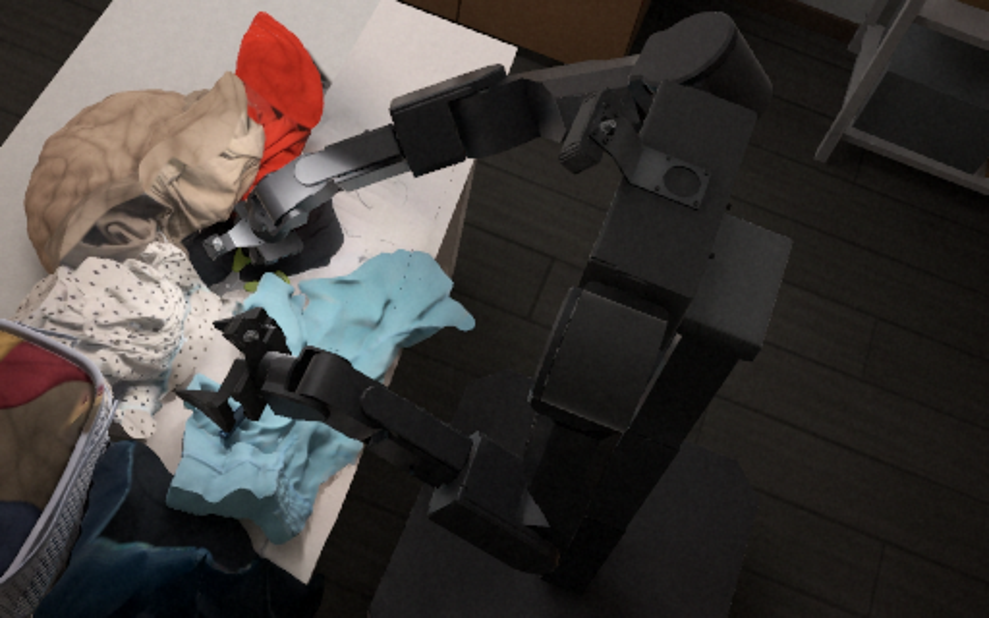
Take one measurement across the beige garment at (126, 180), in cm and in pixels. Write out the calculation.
Real span ≈ 34.5 cm
Edge pixels: (23, 200), (262, 155)
Span in pixels = √((262 - 23)² + (200 - 155)²) = 243 px
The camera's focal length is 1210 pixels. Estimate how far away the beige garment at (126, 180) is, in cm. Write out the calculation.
Depth = focal length · real span / span in pixels = 1210 · 34.5 / 243 = 171.8 cm
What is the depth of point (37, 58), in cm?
291.5
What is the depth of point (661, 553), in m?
2.25
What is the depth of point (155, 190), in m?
1.73
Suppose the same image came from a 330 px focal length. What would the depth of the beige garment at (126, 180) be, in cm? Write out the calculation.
Depth = focal length · real span / span in pixels = 330 · 34.5 / 243 = 46.9 cm
